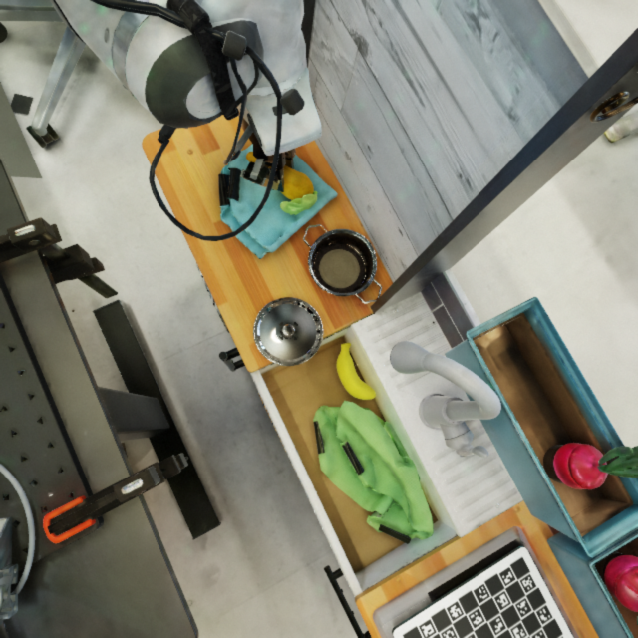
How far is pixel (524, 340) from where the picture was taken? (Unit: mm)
571
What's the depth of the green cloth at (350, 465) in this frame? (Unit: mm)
713
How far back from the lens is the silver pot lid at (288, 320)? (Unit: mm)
670
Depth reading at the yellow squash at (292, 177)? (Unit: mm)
667
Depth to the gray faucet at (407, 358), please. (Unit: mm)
515
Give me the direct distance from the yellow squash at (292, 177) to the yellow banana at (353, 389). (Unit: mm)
329
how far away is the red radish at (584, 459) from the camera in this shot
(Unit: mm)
508
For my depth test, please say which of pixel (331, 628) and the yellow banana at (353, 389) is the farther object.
pixel (331, 628)
